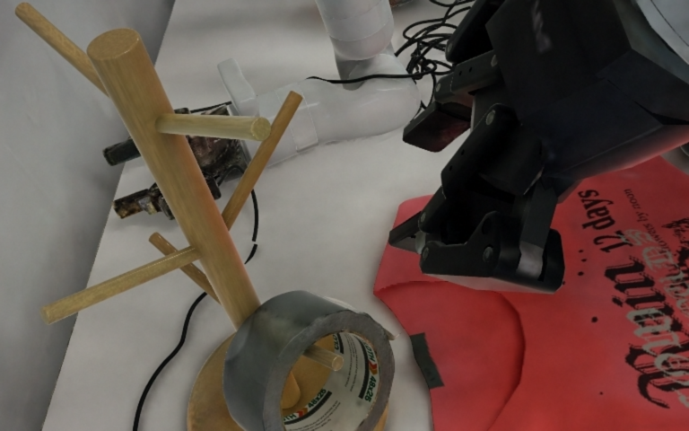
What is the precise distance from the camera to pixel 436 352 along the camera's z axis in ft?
1.70

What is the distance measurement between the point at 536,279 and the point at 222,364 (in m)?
0.38

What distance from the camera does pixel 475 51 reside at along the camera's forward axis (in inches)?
11.18

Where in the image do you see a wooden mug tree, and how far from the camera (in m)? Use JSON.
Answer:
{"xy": [165, 132], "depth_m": 0.278}

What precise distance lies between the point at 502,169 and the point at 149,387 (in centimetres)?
42.6

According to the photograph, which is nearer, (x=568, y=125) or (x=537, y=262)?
(x=568, y=125)

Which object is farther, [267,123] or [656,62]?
[267,123]

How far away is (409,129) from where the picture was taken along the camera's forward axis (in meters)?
0.32

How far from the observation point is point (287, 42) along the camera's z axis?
869 mm

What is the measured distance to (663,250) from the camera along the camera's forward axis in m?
0.51

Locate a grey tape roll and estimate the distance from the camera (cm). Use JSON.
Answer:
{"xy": [279, 336], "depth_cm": 36.9}

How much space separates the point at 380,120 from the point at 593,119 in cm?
52.1

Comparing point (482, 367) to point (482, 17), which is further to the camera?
point (482, 367)

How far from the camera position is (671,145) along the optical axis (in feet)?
0.60

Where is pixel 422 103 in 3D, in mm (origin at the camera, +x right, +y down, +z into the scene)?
(89, -127, 712)

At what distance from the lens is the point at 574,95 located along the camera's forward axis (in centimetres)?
17.0

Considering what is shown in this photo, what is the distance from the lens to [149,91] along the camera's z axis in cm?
27.0

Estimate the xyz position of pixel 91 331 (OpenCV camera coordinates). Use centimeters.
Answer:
(-24.1, 11.1, 59.4)

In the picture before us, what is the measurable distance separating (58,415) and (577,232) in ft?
1.57
